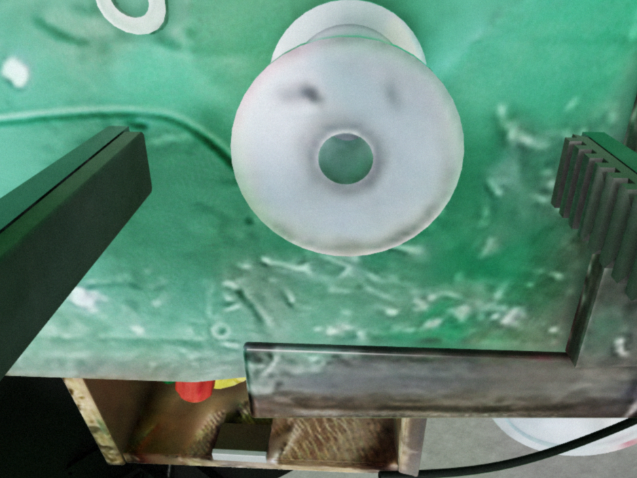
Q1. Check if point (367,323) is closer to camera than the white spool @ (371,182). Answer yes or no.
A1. no

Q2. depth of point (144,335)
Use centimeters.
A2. about 18.8 cm

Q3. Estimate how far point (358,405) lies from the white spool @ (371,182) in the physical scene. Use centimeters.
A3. about 12.0 cm

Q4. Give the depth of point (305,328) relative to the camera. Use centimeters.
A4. about 18.4 cm

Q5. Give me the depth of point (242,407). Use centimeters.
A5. about 42.5 cm

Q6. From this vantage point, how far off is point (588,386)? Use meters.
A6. about 0.186 m

